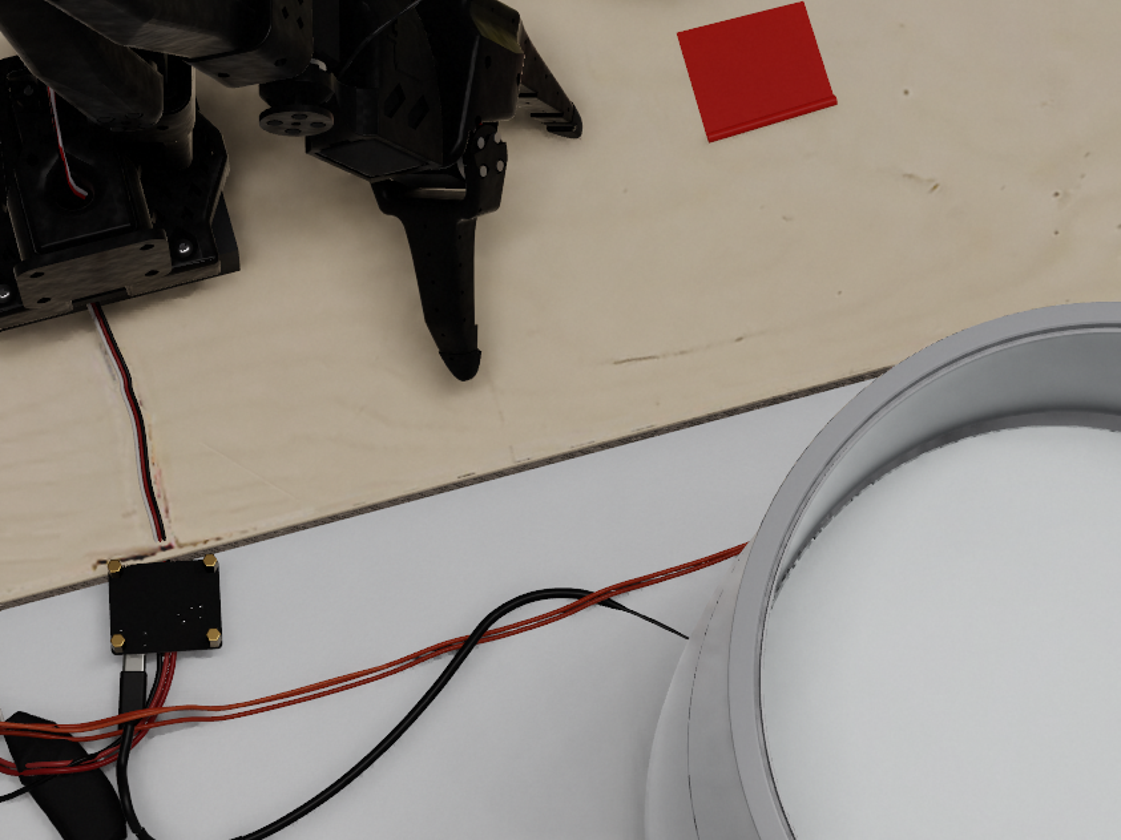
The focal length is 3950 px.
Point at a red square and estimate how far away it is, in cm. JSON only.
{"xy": [755, 71], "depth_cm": 143.8}
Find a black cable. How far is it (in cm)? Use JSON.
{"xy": [487, 621], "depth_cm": 137.9}
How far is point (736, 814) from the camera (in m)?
1.161
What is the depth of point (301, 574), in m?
1.383
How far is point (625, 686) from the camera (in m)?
1.381
